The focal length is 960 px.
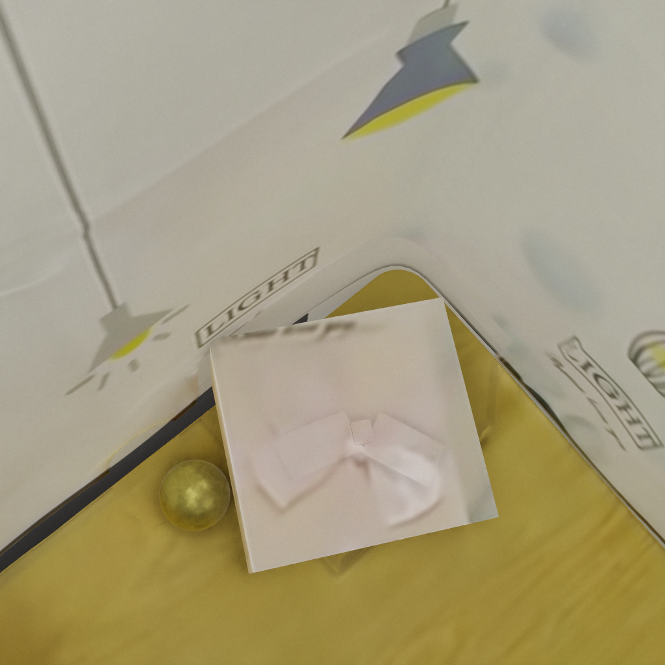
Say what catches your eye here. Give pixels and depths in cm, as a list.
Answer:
- pale pink gift box (399,452): 62.7 cm
- gold ornament ball (182,499): 64.5 cm

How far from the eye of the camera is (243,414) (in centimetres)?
62.5

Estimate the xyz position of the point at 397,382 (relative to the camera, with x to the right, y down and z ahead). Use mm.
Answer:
(43, 34, 643)

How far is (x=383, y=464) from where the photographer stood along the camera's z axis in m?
0.628

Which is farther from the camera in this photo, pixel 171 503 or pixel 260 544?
pixel 171 503

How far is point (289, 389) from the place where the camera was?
633 mm

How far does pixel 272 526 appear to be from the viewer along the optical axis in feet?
1.998

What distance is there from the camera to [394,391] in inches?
25.25

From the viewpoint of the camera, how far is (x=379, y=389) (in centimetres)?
64.0

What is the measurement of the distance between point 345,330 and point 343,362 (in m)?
0.022

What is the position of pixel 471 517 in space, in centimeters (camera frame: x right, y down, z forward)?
(9.1, 12.1, 62.6)

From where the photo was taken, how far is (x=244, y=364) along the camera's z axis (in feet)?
2.077

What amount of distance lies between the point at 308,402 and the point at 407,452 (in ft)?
0.238

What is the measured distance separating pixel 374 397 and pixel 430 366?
0.045m

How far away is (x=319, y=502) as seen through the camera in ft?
2.023

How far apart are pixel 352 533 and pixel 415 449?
2.68 inches
